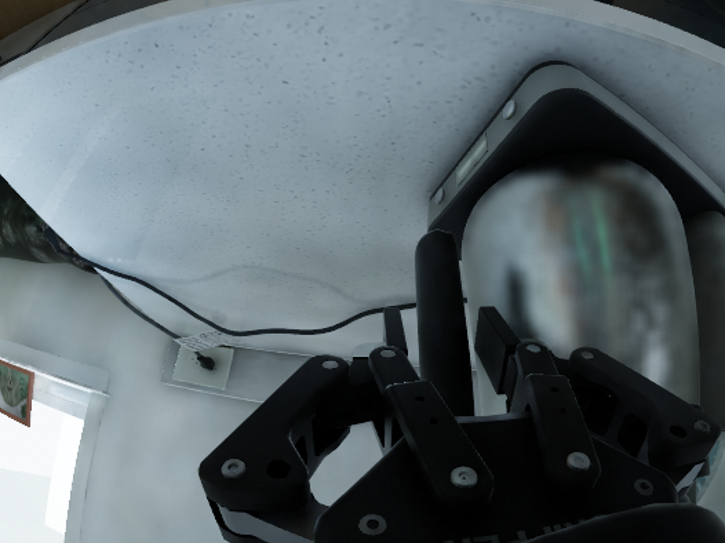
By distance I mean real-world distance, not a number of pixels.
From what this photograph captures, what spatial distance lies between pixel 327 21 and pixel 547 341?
0.201m

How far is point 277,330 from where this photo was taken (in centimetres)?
50.6

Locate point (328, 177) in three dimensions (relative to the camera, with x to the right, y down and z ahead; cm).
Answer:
(-2.7, -7.5, 30.6)

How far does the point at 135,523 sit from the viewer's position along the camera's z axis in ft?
1.915

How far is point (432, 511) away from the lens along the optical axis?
65mm

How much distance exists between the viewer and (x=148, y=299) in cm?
59.9

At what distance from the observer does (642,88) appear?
18.4 cm

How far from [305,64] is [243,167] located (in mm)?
116

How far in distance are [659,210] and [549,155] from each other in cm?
7.1

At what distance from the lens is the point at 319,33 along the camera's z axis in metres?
0.197

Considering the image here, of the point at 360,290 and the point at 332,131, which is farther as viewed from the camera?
the point at 360,290

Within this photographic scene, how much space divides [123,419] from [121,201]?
57.8 cm

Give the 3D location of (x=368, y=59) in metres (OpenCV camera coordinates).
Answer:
(0.004, -0.125, 0.210)

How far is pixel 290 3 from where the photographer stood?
180mm

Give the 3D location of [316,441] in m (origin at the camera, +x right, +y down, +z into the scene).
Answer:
(-0.014, 0.052, 0.112)

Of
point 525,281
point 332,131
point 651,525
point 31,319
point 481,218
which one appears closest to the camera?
point 651,525

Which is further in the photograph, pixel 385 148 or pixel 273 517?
pixel 385 148

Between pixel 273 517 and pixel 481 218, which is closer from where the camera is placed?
pixel 273 517

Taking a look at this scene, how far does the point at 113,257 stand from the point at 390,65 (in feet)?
1.510

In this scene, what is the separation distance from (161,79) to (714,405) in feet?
1.387

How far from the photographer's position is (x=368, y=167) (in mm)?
291

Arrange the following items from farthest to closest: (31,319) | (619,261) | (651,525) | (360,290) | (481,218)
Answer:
(31,319) → (360,290) → (481,218) → (619,261) → (651,525)

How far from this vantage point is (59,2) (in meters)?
0.854
